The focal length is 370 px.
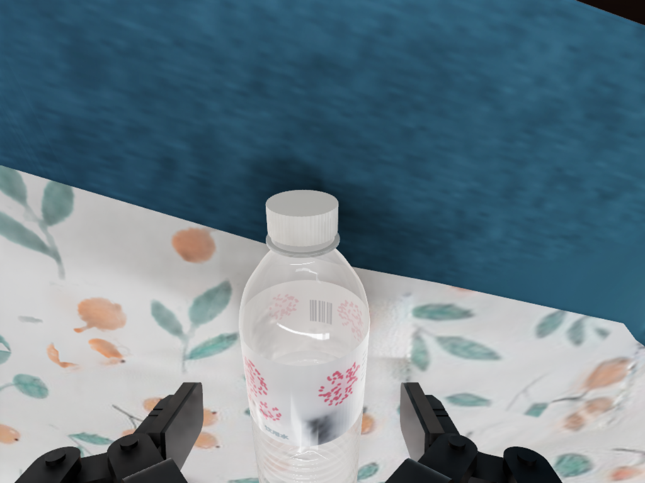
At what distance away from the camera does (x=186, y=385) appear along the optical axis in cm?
15.1

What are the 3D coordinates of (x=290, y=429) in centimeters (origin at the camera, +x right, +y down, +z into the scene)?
(-1.5, 8.9, 17.5)

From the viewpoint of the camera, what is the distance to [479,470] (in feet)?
0.359

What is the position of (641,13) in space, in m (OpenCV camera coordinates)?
(0.474, -0.339, 0.545)

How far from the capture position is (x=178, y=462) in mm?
132

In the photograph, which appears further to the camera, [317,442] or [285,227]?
[317,442]

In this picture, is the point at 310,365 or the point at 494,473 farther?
the point at 310,365

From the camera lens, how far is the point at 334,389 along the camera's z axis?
166mm

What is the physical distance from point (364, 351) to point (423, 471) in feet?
0.261

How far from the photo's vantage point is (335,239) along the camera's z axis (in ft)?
0.526

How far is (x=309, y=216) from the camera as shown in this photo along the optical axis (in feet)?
0.465

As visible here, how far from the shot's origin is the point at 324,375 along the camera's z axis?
6.26 inches

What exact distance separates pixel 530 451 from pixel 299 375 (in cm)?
8.6

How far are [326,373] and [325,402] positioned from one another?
0.018 metres

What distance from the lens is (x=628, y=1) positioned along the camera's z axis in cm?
56.5

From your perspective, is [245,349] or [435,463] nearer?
[435,463]

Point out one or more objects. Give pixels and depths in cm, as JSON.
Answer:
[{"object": "clear plastic water bottle", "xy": [315, 360], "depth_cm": 15.4}]
